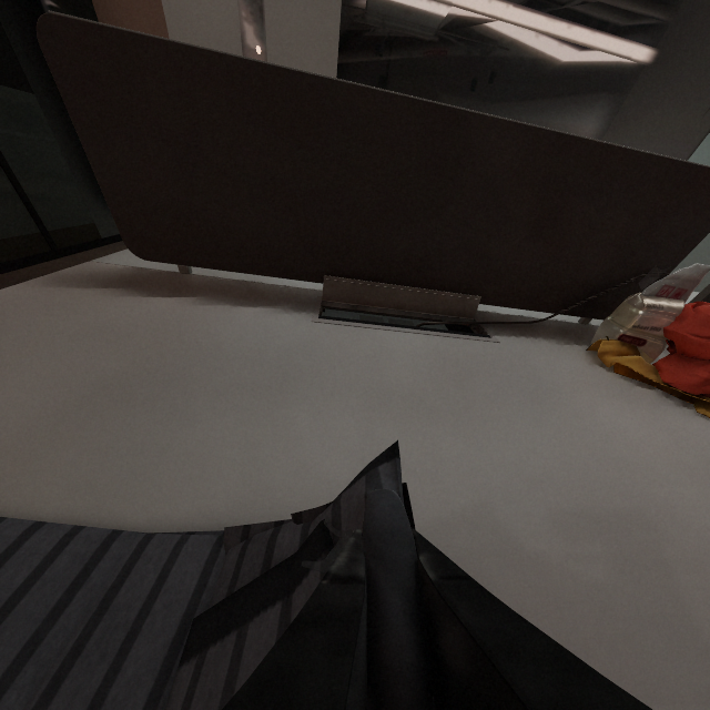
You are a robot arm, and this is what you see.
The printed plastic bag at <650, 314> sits 0.453 m from the camera.
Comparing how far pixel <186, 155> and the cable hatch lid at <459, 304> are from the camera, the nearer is pixel <186, 155>.
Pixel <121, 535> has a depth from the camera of 0.158 m.
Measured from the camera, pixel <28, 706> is 0.106 m away.
